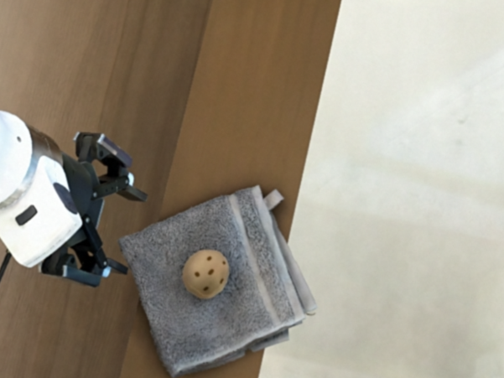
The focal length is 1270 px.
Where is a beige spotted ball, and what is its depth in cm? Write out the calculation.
Location: (210, 269)
Endpoints: (205, 249), (205, 298)
Size in pixels = 298 - 249 = 49 px
Actual size: about 5.3 cm
Depth = focal length * actual size / size in pixels = 1270 * 5.3 / 49 = 137.4 cm
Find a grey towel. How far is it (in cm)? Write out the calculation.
Location: (266, 271)
Endpoints: (143, 308), (292, 254)
Size in pixels = sqrt((292 - 143)^2 + (308 - 254)^2) = 158 px
Actual size: about 18.1 cm
Depth = focal length * actual size / size in pixels = 1270 * 18.1 / 158 = 145.5 cm
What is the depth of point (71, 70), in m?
1.61
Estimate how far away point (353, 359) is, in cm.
228.2
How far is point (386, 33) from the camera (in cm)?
242.1
